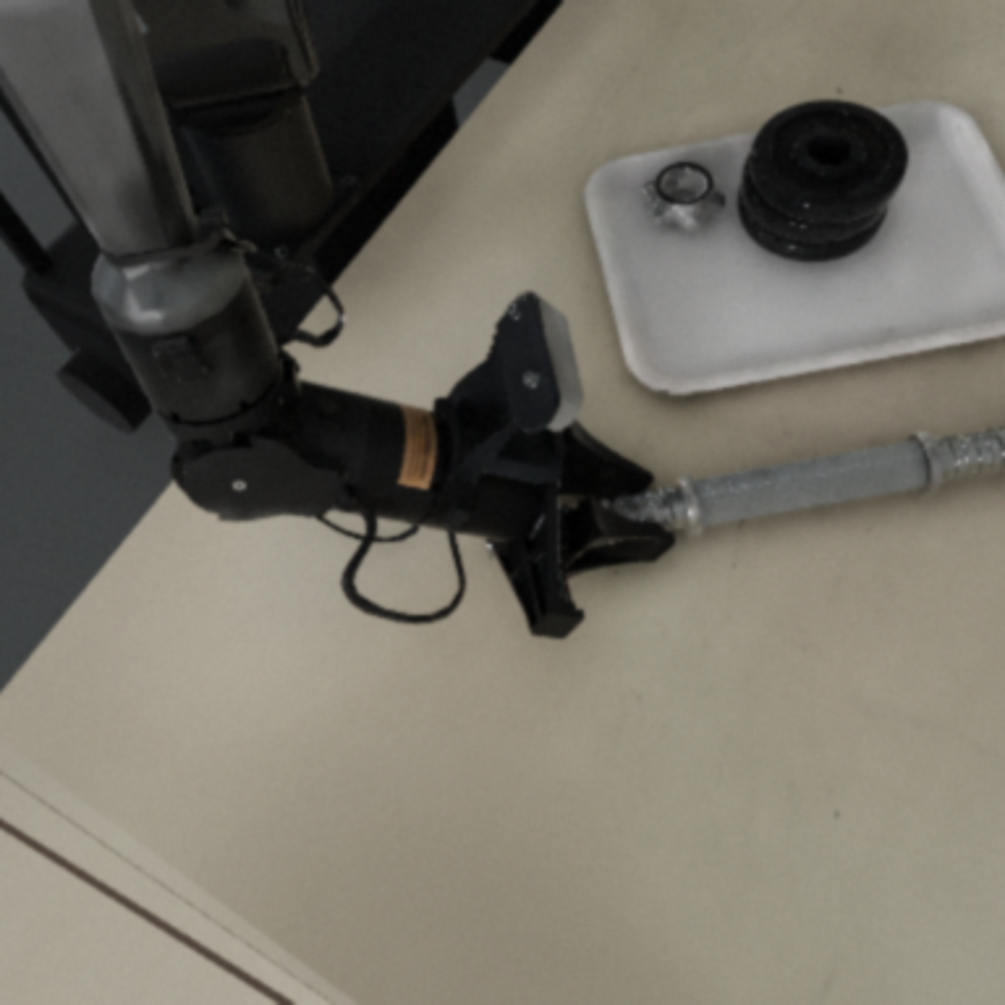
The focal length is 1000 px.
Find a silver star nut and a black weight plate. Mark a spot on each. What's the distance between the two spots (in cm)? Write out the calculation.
Silver star nut: pixel (705, 192), depth: about 65.2 cm
Black weight plate: pixel (878, 174), depth: about 61.1 cm
Gap across the image: about 9.7 cm
Depth gap = 65.2 - 61.1 = 4.1 cm
Distance = sqrt(gap across the image^2 + depth gap^2) = sqrt(9.7^2 + 4.1^2) = 10.5 cm
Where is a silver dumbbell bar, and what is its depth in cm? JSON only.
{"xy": [940, 459], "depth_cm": 53.2}
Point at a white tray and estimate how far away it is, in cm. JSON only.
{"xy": [765, 307], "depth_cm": 62.5}
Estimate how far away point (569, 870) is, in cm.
48.6
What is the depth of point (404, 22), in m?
0.751
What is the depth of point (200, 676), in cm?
55.5
